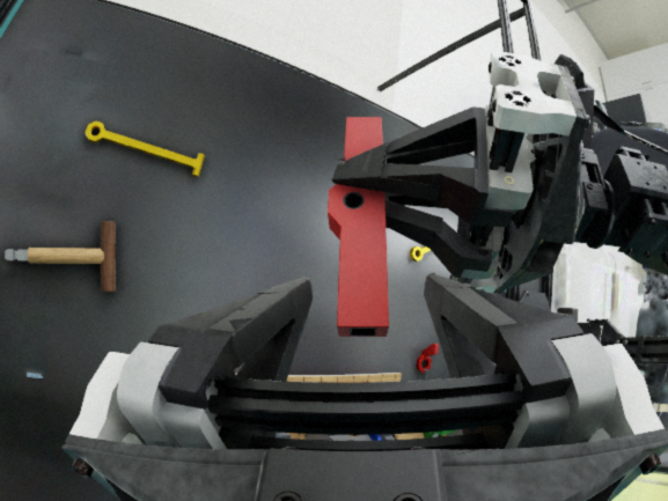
### Estimate how much forward motion is left before the fingertips come level with the rod at <138, 145>. (in centimetres) Answer in JSON.
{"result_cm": 17.3}

### What distance lies between the surface at <136, 315> and the tips of the gripper (centimetres)? Answer in JSON.
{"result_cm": 26.5}

### Need depth of the surface at <7, 266> from the camera. (in centimetres) Answer in JSON.
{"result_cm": 21.5}

### What is the two-direction offset between the gripper axis and the rod at <138, 145> (centimetres)? Answer in JSON. Positive means right and up.
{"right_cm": -22.5, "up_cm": 2.9}

### To get my fingers lined up with the surface at <76, 242>, which way and how far do I move sideways (centimetres)? Answer in JSON. Positive means right.
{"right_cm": -27.2}

### Report the distance the surface at <76, 242> lies ahead of the fingertips along the gripper's heading. (in centimetres) Answer in JSON.
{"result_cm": 9.7}

